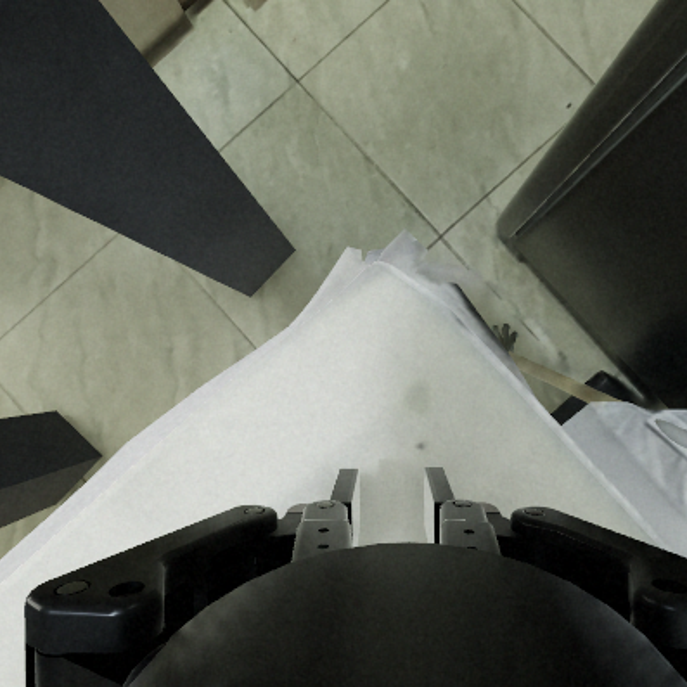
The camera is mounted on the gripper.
<question>Is the target, the fridge door at (675, 33), left or right of where the fingers are? Format: JSON</question>
<answer>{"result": "right"}</answer>
<question>In image space from the wrist cam, does the gripper go up or down toward the fridge door at (675, 33)? Format: JSON</question>
<answer>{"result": "up"}</answer>
<question>How far to go forward till I'm level with the fridge door at (675, 33)? Measure in mm. Format: JSON</question>
<answer>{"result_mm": 203}</answer>
